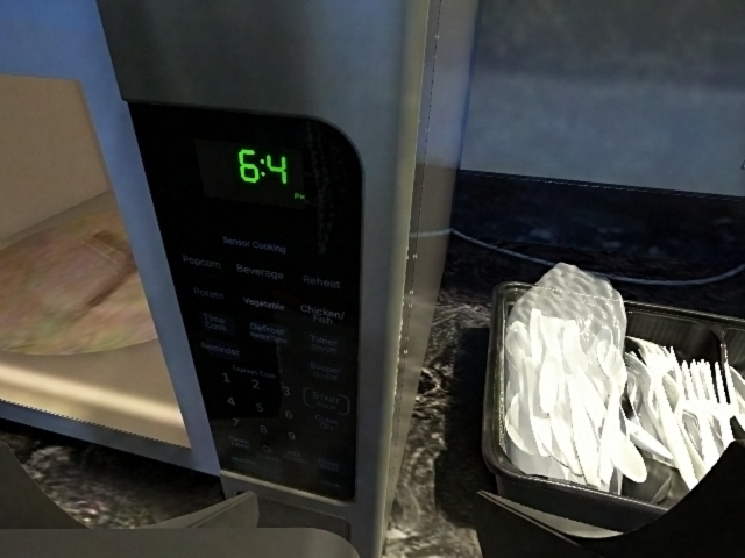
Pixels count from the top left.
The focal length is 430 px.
Query: Between the plastic utensil at (x=647, y=396) and pixel (x=110, y=496), which sits closer to the tool tip?
Result: Closer one's pixel (x=110, y=496).
Query: How far do the fingertips need to slide left or right to match up with pixel (x=42, y=356)? Report lengths in inches.
Result: That's 11.4in to the left.
Query: Is pixel (x=597, y=350) sitting left or right of the fingertips?
Result: Right, judging by the image.
